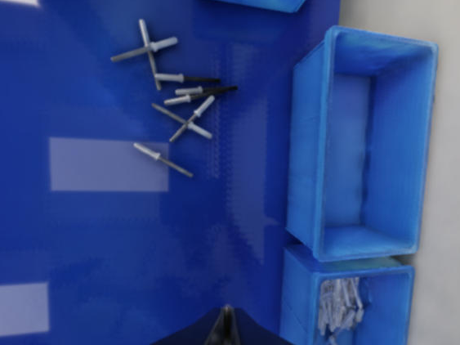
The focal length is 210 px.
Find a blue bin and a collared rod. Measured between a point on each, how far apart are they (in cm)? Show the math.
Blue bin: at (381, 119), depth ~ 17.6 cm
Collared rod: at (212, 80), depth ~ 15.9 cm
Offset in the image plane ~ 14.4 cm
Depth offset = 17.6 - 15.9 = 1.7 cm
Straight-line distance = sqrt(offset in the image plane**2 + depth offset**2) = sqrt(14.4**2 + 1.7**2) = 14.5 cm
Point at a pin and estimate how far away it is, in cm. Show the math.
Position in the image: (154, 46)
Edges: (113, 62), (176, 38)
Size in pixels = sqrt((176 - 113)**2 + (62 - 38)**2) = 67 px
Real size ~ 4.7 cm
Depth = focal length * real size / size in pixels = 210 * 4.7 / 67 = 14.7 cm
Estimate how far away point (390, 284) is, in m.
0.17
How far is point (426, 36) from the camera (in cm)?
14.9
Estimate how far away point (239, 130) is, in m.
0.17
